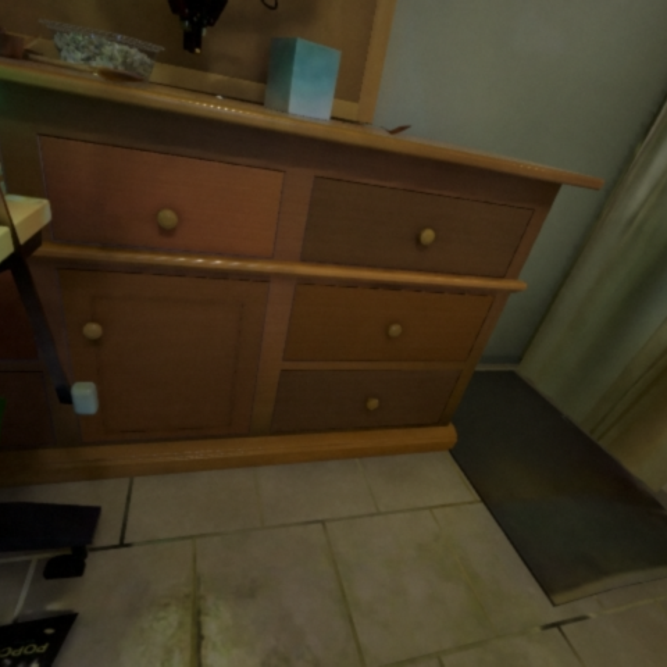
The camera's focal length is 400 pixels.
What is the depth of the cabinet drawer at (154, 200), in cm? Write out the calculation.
Actual size ≈ 17.2 cm
Edges: (149, 247), (161, 153)
Size in pixels = √((161 - 149)² + (247 - 153)²) = 95 px
Distance = focal length · actual size / size in pixels = 400 · 17.2 / 95 = 72.4 cm
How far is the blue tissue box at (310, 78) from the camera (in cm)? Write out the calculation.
Actual size ≈ 15.0 cm
Edges: (268, 71), (336, 83)
Size in pixels = √((336 - 268)² + (83 - 71)²) = 69 px
Distance = focal length · actual size / size in pixels = 400 · 15.0 / 69 = 87.0 cm
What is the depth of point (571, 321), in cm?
160.0
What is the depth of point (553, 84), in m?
1.24
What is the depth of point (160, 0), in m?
0.84
